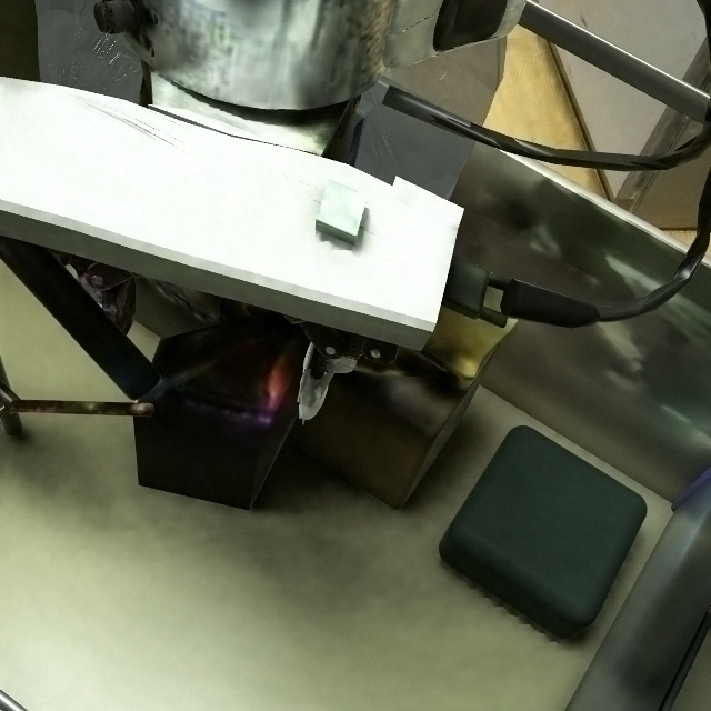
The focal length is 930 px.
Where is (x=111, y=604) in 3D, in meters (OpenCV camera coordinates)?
(-0.121, 0.124, 0.463)

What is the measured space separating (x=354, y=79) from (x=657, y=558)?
1.105ft

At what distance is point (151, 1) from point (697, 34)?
54.3 cm

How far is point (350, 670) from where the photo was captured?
46.4cm

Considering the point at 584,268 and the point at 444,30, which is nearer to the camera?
the point at 444,30

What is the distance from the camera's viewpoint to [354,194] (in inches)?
9.47

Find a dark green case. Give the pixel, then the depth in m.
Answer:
(533,499), 0.488 m

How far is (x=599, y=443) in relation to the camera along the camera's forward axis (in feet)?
1.792

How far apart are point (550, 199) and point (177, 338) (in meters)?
0.192

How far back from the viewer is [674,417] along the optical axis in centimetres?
49.6

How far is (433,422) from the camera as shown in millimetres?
445

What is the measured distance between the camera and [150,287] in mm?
514

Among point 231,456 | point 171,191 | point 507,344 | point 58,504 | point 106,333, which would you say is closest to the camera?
point 171,191

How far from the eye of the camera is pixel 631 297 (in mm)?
455

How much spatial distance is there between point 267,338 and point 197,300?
9.3 centimetres

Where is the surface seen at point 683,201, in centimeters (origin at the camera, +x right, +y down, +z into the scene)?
(29.4, -13.8, 83.1)

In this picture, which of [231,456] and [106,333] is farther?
[231,456]

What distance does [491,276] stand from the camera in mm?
254
